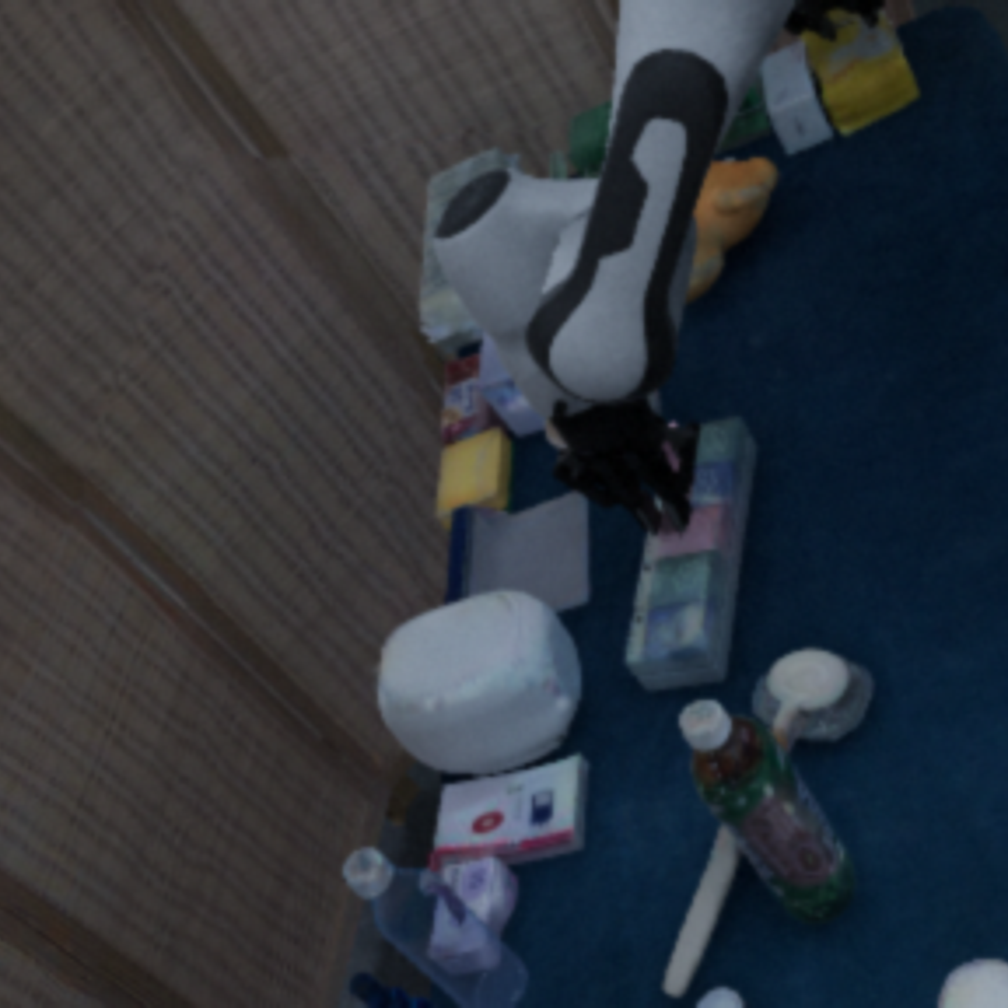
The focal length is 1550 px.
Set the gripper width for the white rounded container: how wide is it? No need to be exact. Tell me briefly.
Probably around 7 in.
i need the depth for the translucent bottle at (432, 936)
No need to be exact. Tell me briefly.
It's 42 in away.
